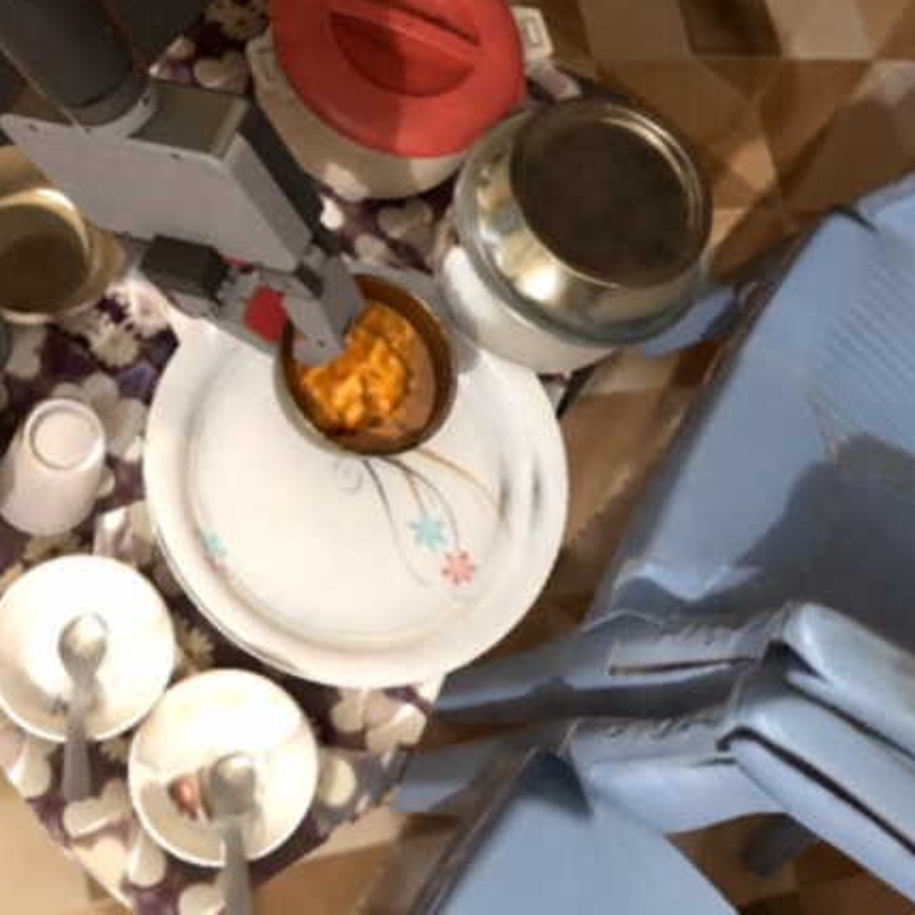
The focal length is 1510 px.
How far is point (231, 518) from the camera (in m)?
1.01
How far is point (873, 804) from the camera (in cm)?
89.0
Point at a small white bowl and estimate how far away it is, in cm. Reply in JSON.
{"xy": [39, 674], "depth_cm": 92.8}
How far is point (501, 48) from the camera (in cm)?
110.5
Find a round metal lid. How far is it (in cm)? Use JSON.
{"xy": [640, 191], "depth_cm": 104.8}
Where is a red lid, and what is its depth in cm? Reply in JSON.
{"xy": [364, 18], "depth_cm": 106.9}
